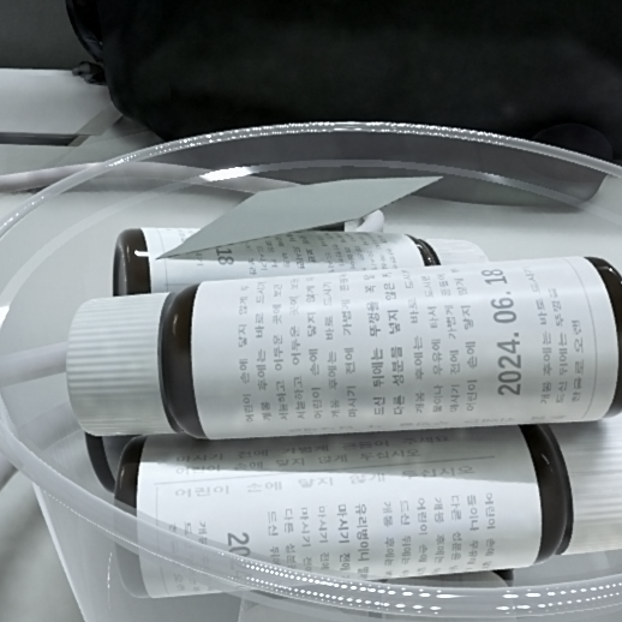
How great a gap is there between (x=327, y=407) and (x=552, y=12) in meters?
0.26

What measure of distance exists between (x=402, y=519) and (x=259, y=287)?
0.123 feet

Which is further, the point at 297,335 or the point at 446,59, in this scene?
the point at 446,59

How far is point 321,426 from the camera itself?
3.54 inches

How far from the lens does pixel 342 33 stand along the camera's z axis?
0.905 feet

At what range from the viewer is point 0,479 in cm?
11.6

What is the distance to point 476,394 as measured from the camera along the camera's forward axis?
85 mm

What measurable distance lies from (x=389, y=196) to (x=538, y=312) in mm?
51

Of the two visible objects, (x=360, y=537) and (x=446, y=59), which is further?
(x=446, y=59)

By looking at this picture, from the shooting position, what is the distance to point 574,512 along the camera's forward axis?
0.300 feet

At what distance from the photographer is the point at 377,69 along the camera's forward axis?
0.28 meters

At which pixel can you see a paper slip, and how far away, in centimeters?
(352, 198), 12.6 centimeters

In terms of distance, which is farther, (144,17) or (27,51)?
(27,51)

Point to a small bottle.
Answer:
(395, 318)

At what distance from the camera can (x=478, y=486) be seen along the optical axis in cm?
9.0

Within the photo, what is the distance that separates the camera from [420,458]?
91 millimetres

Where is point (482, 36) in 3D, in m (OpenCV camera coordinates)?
(0.075, -0.121, 0.278)

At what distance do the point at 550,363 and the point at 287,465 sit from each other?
3.8 centimetres

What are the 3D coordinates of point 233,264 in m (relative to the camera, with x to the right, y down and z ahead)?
(-0.014, -0.008, 0.113)
